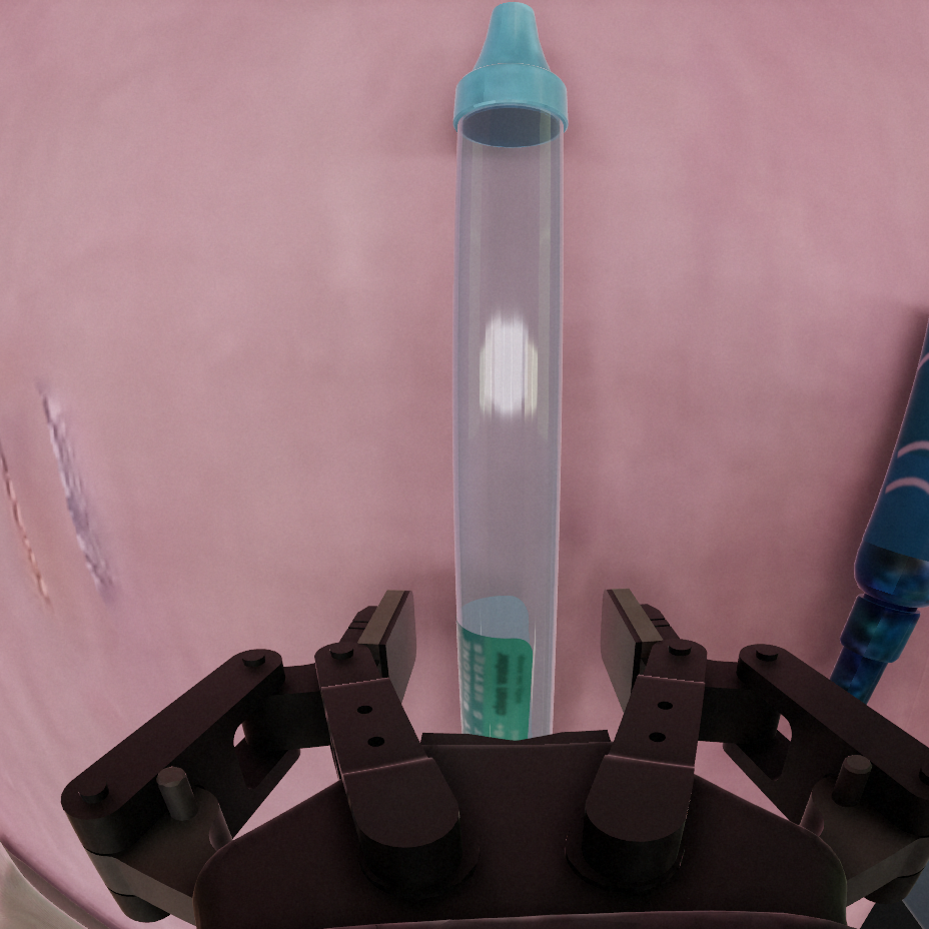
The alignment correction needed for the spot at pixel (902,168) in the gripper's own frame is 15.0 cm to the right and 15.7 cm up.
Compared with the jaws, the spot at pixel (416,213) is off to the left.
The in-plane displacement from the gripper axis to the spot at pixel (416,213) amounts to 2.7 cm to the left and 11.9 cm up.
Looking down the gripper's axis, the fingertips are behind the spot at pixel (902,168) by 2.1 cm.
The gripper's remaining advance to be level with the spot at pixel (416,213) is 2.0 cm.
